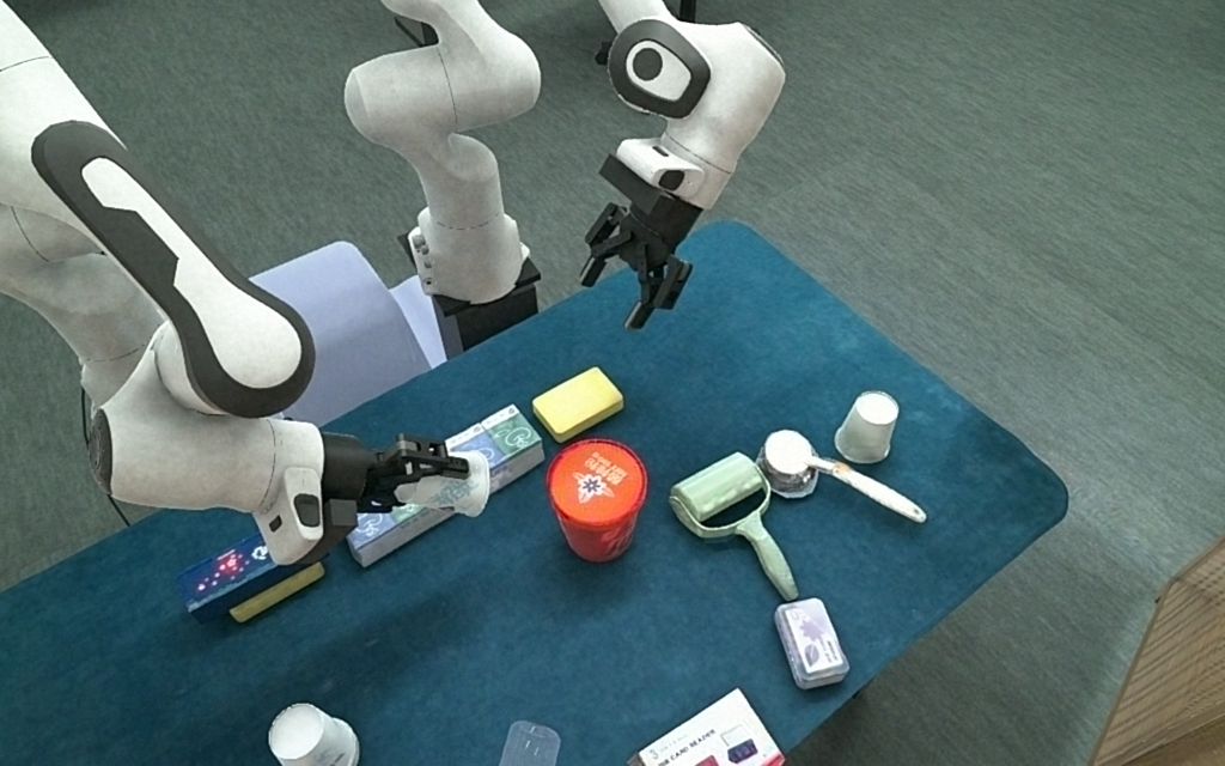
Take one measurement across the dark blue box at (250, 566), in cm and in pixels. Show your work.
True size ~ 6.6 cm
Endpoints: (238, 542), (264, 591)
Size in pixels = sqrt((264 - 238)**2 + (591 - 542)**2) = 55 px
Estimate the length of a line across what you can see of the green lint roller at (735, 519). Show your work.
True size ~ 18.8 cm
Endpoints: (704, 469), (786, 600)
Size in pixels = sqrt((786 - 704)**2 + (600 - 469)**2) = 155 px
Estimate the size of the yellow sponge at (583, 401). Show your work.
True size ~ 11.5 cm
Endpoints: (542, 424), (613, 385)
Size in pixels = sqrt((613 - 542)**2 + (424 - 385)**2) = 81 px
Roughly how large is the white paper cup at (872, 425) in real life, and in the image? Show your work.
True size ~ 10.3 cm
Endpoints: (850, 460), (890, 397)
Size in pixels = sqrt((890 - 850)**2 + (460 - 397)**2) = 75 px
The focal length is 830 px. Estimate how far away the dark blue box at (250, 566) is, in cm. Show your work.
Distance from the camera = focal length * true size / size in pixels = 830 * 6.6 / 55 = 99.6 cm
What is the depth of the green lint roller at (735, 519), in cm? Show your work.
Distance from the camera = focal length * true size / size in pixels = 830 * 18.8 / 155 = 100.7 cm
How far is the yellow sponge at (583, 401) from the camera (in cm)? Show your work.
Distance from the camera = focal length * true size / size in pixels = 830 * 11.5 / 81 = 117.8 cm
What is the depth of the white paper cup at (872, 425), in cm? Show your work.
Distance from the camera = focal length * true size / size in pixels = 830 * 10.3 / 75 = 114.0 cm
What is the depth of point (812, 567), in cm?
103.1
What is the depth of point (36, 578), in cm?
103.0
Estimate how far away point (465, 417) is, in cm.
118.0
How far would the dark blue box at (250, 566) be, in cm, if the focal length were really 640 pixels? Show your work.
Distance from the camera = focal length * true size / size in pixels = 640 * 6.6 / 55 = 76.8 cm
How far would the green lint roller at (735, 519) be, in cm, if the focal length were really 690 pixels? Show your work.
Distance from the camera = focal length * true size / size in pixels = 690 * 18.8 / 155 = 83.7 cm
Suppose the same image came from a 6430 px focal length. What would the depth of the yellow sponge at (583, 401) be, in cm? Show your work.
Distance from the camera = focal length * true size / size in pixels = 6430 * 11.5 / 81 = 912.9 cm
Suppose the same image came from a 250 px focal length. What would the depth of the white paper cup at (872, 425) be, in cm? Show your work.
Distance from the camera = focal length * true size / size in pixels = 250 * 10.3 / 75 = 34.3 cm
